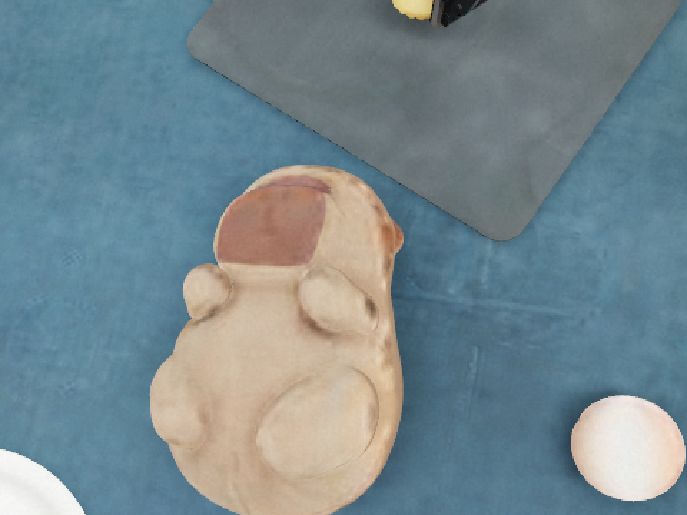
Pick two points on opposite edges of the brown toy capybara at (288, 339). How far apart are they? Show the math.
Physical size ≈ 12.8 cm
Edges: (177, 339), (396, 339)
Size in pixels = 396 - 177 = 219 px
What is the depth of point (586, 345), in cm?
56.1
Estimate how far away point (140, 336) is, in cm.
60.6
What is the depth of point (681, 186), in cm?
58.1
